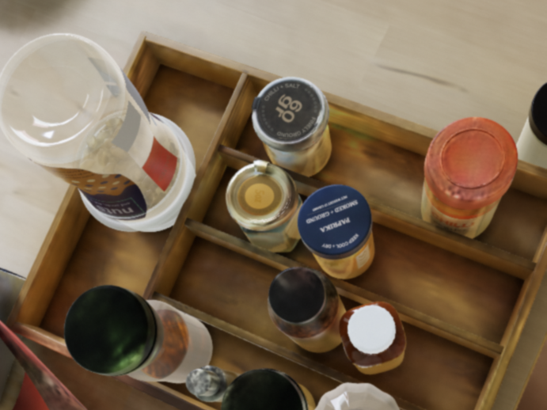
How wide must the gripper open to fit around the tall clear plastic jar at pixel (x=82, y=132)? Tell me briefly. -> My estimate is 75 millimetres.
